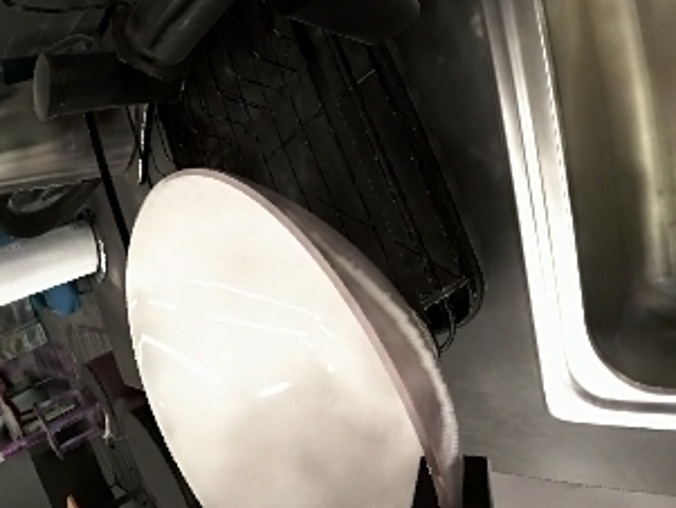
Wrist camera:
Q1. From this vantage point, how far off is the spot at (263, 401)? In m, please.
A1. 0.244 m from the camera.

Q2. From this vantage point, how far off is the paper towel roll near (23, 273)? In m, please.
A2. 0.773 m from the camera.

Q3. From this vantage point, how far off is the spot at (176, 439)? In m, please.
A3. 0.240 m from the camera.

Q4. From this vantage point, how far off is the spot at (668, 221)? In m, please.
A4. 0.378 m from the camera.

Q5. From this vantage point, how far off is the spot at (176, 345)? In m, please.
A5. 0.238 m from the camera.

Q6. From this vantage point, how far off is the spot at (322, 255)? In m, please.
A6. 0.116 m from the camera.

